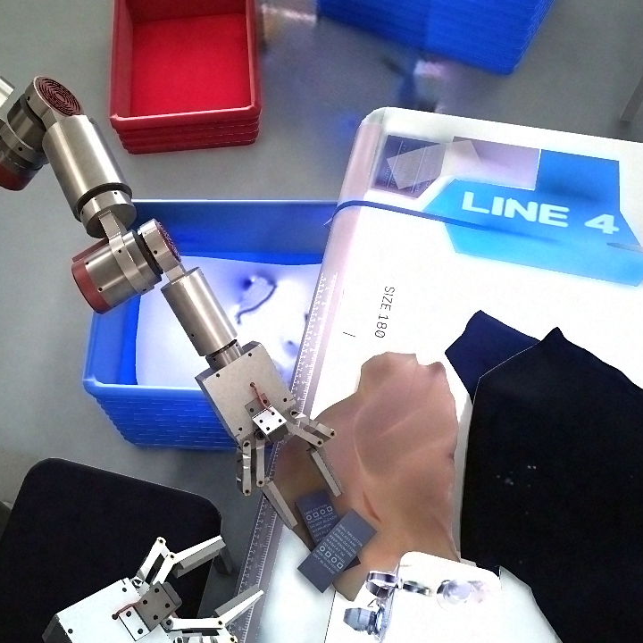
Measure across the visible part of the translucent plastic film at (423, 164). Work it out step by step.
True size ≈ 13.1 cm
Edge pixels: (392, 172), (476, 153)
Size in pixels = √((476 - 392)² + (172 - 153)²) = 86 px
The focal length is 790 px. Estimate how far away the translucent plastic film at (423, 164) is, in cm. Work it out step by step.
Depth = focal length × true size / size in pixels = 790 × 13.1 / 86 = 120.3 cm
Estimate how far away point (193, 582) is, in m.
1.230
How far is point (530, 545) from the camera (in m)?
0.905
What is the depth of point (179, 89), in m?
2.306
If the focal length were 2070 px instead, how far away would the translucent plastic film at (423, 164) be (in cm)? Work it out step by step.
Depth = focal length × true size / size in pixels = 2070 × 13.1 / 86 = 315.3 cm
